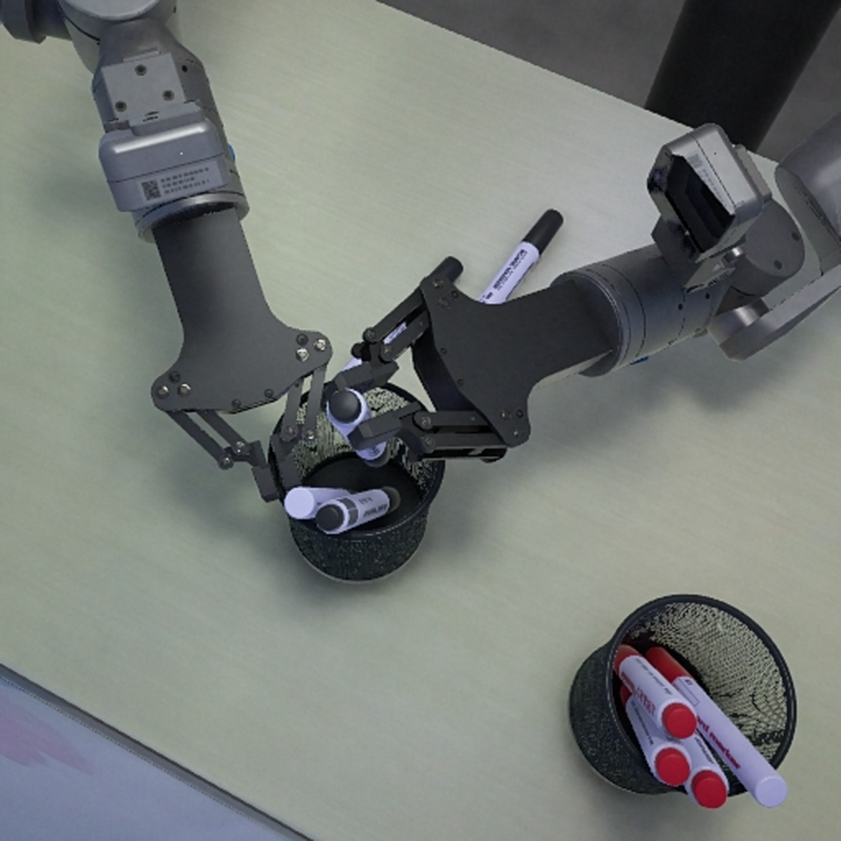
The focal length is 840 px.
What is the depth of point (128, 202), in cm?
29.6
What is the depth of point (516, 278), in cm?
59.5
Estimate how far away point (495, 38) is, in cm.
176.8
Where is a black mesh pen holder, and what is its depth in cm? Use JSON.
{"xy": [603, 693], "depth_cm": 39.4}
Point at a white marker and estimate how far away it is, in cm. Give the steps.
Pixel: (728, 746)
Edge pixels: (716, 751), (739, 731)
Size in pixels = √((739 - 716)² + (751 - 731)²) = 30 px
Real size ≈ 1.4 cm
Distance = focal length × real size / size in pixels = 840 × 1.4 / 30 = 39.2 cm
